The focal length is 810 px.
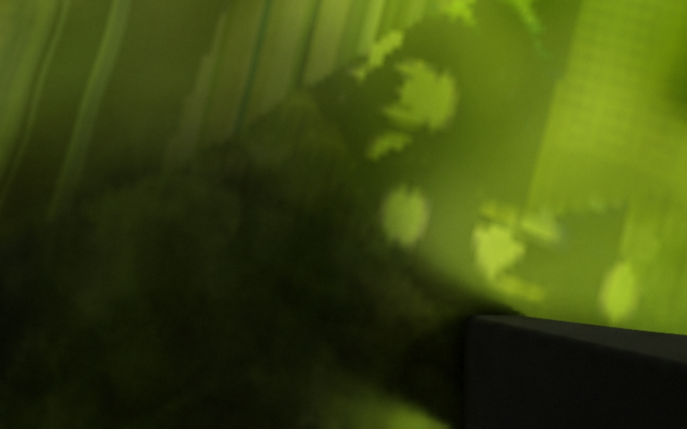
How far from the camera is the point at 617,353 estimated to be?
34 mm

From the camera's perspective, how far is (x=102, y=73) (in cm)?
6.8

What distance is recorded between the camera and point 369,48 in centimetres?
6.9

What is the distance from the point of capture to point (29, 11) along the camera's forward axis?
0.233 feet

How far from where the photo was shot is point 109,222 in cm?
6.7

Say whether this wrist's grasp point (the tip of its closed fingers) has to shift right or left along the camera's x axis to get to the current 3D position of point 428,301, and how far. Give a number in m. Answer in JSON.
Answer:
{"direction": "right", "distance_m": 0.017}

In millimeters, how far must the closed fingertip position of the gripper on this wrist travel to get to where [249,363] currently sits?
13

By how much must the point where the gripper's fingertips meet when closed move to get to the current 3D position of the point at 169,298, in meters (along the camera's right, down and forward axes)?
(-0.004, -0.009, -0.011)

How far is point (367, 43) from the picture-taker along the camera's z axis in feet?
0.23

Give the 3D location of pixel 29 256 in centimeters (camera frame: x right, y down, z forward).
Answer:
(-2.6, 0.3, 6.6)

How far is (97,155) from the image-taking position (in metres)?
0.07

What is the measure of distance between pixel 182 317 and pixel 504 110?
0.105 ft

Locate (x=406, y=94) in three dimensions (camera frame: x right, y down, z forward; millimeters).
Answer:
(5, -10, 68)

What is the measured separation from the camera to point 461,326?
0.07 metres

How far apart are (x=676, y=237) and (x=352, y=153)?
0.03 metres

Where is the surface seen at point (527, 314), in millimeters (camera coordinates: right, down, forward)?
(15, 8, 64)

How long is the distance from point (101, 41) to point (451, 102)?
3.0 cm

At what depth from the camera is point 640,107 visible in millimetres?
65

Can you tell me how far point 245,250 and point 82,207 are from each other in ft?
0.04
